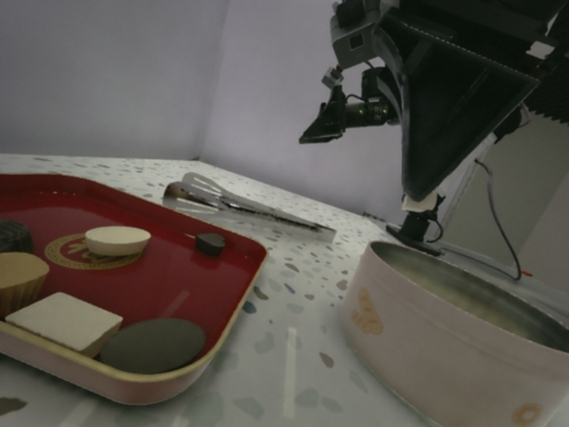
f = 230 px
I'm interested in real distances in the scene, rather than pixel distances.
### how far apart pixel <364, 286> and pixel <448, 323>
5.4 centimetres

### does the pink round tin near <448, 337> sit further than 20 centimetres away from the lens
Yes or no?
No

### Quick one: how much further out is the dark chocolate near <203, 245> than the white oval chocolate near <137, 240>?
3.8 centimetres

